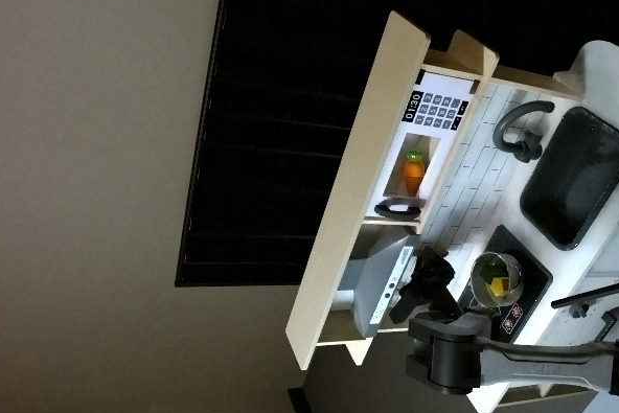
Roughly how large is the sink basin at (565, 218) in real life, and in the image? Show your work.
Real size ≈ 24.2 cm
Edge pixels: (538, 230), (608, 122)
Apparent size = sqrt((608 - 538)^2 + (230 - 122)^2) = 129 px
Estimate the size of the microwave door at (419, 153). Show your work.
Real size ≈ 25.7 cm
Edge pixels: (395, 219), (449, 75)
Apparent size = sqrt((449 - 395)^2 + (219 - 75)^2) = 154 px
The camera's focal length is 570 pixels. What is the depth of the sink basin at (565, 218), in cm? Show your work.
Distance from the camera = focal length * real size / apparent size = 570 * 24.2 / 129 = 106.9 cm
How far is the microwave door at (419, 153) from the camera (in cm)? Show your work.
Distance from the camera = focal length * real size / apparent size = 570 * 25.7 / 154 = 95.1 cm
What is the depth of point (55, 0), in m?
1.802
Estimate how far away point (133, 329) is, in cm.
276.2
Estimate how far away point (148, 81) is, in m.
2.061
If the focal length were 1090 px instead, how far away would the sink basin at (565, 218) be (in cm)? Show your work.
Distance from the camera = focal length * real size / apparent size = 1090 * 24.2 / 129 = 204.5 cm
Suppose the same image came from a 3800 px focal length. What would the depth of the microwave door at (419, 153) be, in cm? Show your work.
Distance from the camera = focal length * real size / apparent size = 3800 * 25.7 / 154 = 634.2 cm
